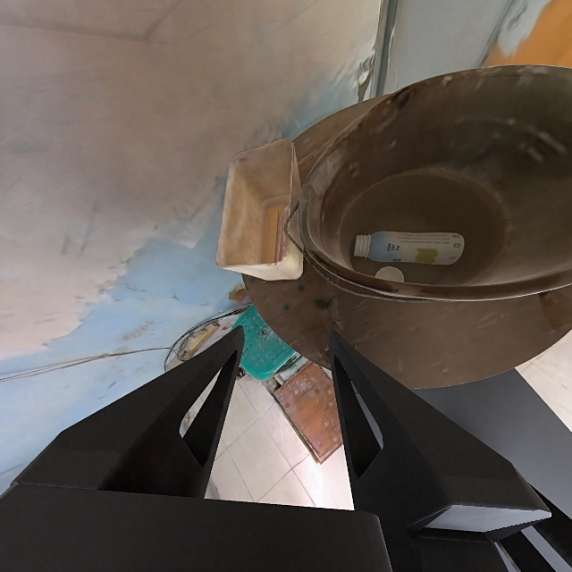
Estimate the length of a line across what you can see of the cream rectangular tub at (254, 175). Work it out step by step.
Real size ~ 21.4 cm
Opposite edges: (257, 146), (259, 277)
Size in the image = sqrt((259 - 257)**2 + (277 - 146)**2) = 131 px
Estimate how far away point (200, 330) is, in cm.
83.4
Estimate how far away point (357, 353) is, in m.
0.08
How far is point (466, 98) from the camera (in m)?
0.17
